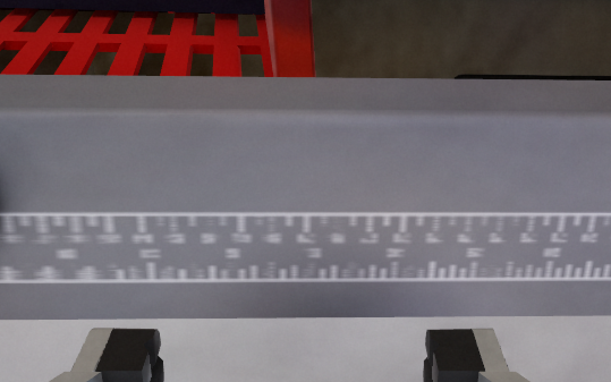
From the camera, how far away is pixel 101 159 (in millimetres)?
222

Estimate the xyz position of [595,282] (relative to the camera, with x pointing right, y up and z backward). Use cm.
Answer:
(9.6, -3.0, -24.4)

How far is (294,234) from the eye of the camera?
0.233m

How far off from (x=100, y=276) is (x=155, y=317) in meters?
0.023

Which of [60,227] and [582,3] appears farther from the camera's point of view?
[582,3]

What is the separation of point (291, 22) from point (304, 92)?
13.8cm

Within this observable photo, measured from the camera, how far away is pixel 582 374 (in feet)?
0.846

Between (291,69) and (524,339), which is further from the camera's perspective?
(291,69)

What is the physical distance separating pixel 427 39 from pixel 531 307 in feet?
2.494

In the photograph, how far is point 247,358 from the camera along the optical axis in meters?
0.251

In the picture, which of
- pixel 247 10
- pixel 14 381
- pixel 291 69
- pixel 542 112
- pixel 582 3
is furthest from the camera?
pixel 582 3

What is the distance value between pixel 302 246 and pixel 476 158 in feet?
0.199

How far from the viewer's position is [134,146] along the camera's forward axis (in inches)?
8.68

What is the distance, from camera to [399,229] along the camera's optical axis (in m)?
0.234

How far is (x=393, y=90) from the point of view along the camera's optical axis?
0.241 m

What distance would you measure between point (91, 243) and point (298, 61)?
173 mm

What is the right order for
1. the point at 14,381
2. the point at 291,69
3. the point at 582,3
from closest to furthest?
the point at 14,381 → the point at 291,69 → the point at 582,3

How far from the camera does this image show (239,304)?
0.796ft

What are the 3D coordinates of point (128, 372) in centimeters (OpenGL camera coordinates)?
(-3.6, -3.7, -15.1)

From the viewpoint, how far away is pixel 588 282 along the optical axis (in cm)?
24.4

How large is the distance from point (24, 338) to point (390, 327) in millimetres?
120

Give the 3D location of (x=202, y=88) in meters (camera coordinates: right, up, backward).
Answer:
(-0.033, 0.033, -0.239)
